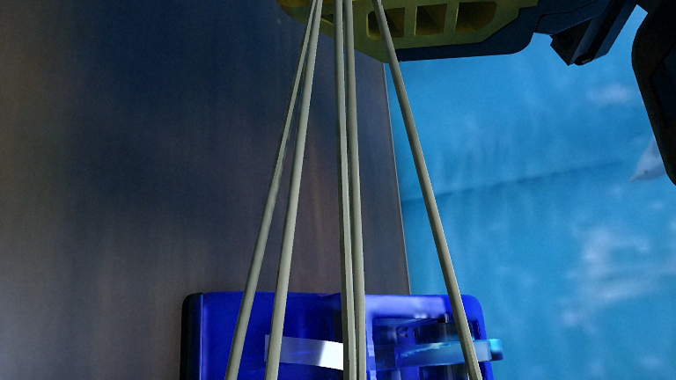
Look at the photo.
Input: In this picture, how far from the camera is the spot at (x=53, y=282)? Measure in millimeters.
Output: Approx. 143 millimeters.
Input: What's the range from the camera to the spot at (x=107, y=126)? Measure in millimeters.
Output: Approx. 172 millimeters.
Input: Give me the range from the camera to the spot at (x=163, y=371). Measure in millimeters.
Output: Approx. 168 millimeters.
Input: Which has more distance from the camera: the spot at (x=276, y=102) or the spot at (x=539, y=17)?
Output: The spot at (x=276, y=102).
